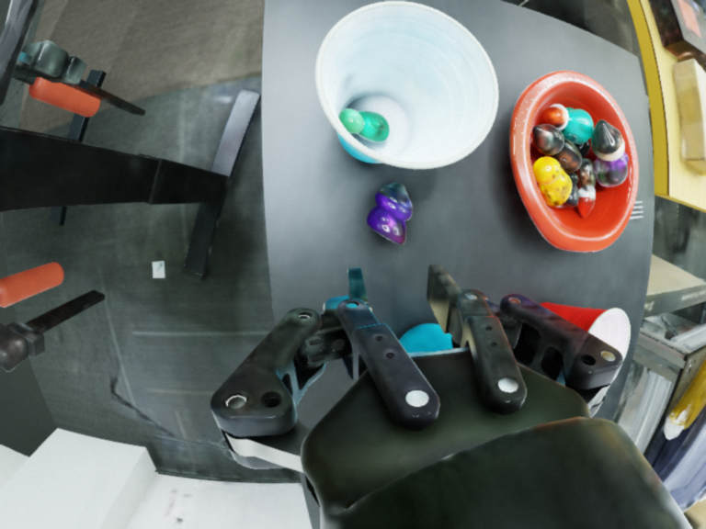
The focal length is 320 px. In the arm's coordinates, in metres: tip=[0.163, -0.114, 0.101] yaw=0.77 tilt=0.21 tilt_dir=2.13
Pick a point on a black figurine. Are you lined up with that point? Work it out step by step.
Black figurine: pixel (552, 135)
Going straight down, the gripper lands at: (367, 254)
Gap right in the image: about 0.160 m
Gap up in the image: about 0.104 m
Image right, in the arm's axes = (cos(yaw), sin(yaw)) = (cos(0.77), sin(0.77)) = (0.718, 0.696)
Image up, in the arm's axes = (-sin(yaw), cos(yaw)) = (-0.696, 0.718)
Move = gap right * image right + gap up * image up = 0.160 * (0.718, 0.696) + 0.104 * (-0.696, 0.718) = (0.042, 0.186) m
Goal = tip + move = (0.163, -0.114) + (0.042, 0.186) = (0.205, 0.072) m
Distance to move = sqrt(0.042^2 + 0.186^2) = 0.191 m
Lined up (within 0.02 m)? 0.191 >= 0.02, so no
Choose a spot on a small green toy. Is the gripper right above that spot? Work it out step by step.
Small green toy: pixel (358, 123)
Going straight down, the gripper lands at: (367, 254)
Gap right in the image: about -0.008 m
Gap up in the image: about 0.102 m
Image right, in the arm's axes = (cos(yaw), sin(yaw)) = (cos(0.77), sin(0.77)) = (0.718, 0.696)
Image up, in the arm's axes = (-sin(yaw), cos(yaw)) = (-0.696, 0.718)
Move = gap right * image right + gap up * image up = -0.008 * (0.718, 0.696) + 0.102 * (-0.696, 0.718) = (-0.077, 0.068) m
Goal = tip + move = (0.163, -0.114) + (-0.077, 0.068) = (0.086, -0.046) m
Distance to move = sqrt((-0.077)^2 + 0.068^2) = 0.103 m
Lined up (within 0.02 m)? 0.103 >= 0.02, so no
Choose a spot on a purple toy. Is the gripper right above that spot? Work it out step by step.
Purple toy: pixel (394, 201)
Going straight down, the gripper lands at: (367, 254)
Gap right in the image: about 0.020 m
Gap up in the image: about 0.043 m
Image right, in the arm's axes = (cos(yaw), sin(yaw)) = (cos(0.77), sin(0.77)) = (0.718, 0.696)
Image up, in the arm's axes = (-sin(yaw), cos(yaw)) = (-0.696, 0.718)
Move = gap right * image right + gap up * image up = 0.020 * (0.718, 0.696) + 0.043 * (-0.696, 0.718) = (-0.016, 0.045) m
Goal = tip + move = (0.163, -0.114) + (-0.016, 0.045) = (0.147, -0.069) m
Distance to move = sqrt((-0.016)^2 + 0.045^2) = 0.048 m
Lined up (within 0.02 m)? 0.048 >= 0.02, so no
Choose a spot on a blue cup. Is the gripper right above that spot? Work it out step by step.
Blue cup: pixel (388, 79)
Going straight down, the gripper lands at: (367, 254)
Gap right in the image: about 0.017 m
Gap up in the image: about 0.141 m
Image right, in the arm's axes = (cos(yaw), sin(yaw)) = (cos(0.77), sin(0.77)) = (0.718, 0.696)
Image up, in the arm's axes = (-sin(yaw), cos(yaw)) = (-0.696, 0.718)
Move = gap right * image right + gap up * image up = 0.017 * (0.718, 0.696) + 0.141 * (-0.696, 0.718) = (-0.086, 0.113) m
Goal = tip + move = (0.163, -0.114) + (-0.086, 0.113) = (0.077, -0.001) m
Distance to move = sqrt((-0.086)^2 + 0.113^2) = 0.142 m
Lined up (within 0.02 m)? 0.142 >= 0.02, so no
